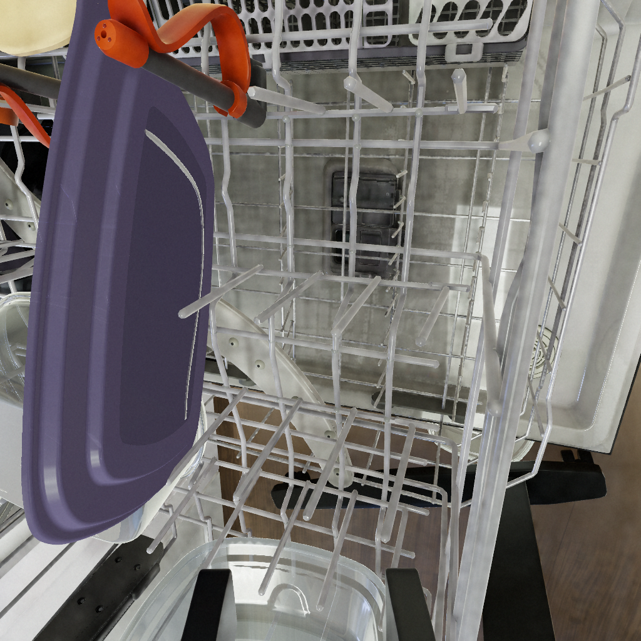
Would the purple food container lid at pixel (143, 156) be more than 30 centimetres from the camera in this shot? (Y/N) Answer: N
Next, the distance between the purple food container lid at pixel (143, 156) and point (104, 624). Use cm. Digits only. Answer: 35.5
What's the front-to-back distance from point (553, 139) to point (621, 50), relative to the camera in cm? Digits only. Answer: 38.8
